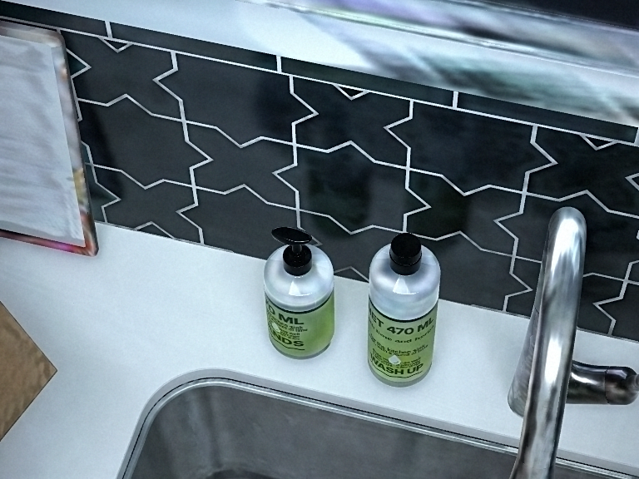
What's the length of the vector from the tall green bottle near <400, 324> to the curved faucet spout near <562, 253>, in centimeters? around 29 cm
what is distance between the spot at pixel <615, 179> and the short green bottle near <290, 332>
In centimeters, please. around 35 cm
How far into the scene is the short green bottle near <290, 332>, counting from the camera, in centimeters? around 140 cm
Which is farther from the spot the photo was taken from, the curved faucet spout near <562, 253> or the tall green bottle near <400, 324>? the tall green bottle
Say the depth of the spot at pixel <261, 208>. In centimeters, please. around 144 cm
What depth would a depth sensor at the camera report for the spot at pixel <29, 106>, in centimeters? around 136 cm
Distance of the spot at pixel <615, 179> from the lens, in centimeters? around 125 cm
